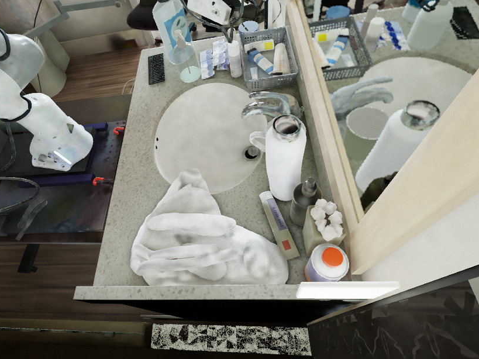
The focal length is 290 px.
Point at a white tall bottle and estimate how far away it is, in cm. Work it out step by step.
Position in the image: (292, 145)
Edges: (265, 157), (302, 157)
Size in pixels = 302 - 265 = 37 px
True size ≈ 7.0 cm
Depth = focal length * true size / size in pixels = 290 * 7.0 / 37 = 54.9 cm
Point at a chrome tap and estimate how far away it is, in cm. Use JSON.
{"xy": [292, 106], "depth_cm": 72.9}
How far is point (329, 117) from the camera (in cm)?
61.5
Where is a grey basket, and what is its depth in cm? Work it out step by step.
Position in the image: (265, 79)
Edges: (242, 63), (294, 54)
Size in pixels = sqrt((294 - 242)^2 + (63 - 54)^2) = 53 px
True size ≈ 15.7 cm
Depth = focal length * true size / size in pixels = 290 * 15.7 / 53 = 85.9 cm
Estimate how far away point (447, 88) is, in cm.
24.6
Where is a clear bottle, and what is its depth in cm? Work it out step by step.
Position in the image: (190, 67)
Edges: (176, 29), (193, 81)
Size in pixels = sqrt((193 - 176)^2 + (81 - 29)^2) = 55 px
True size ≈ 17.4 cm
Depth = focal length * true size / size in pixels = 290 * 17.4 / 55 = 91.7 cm
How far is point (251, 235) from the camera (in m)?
0.65
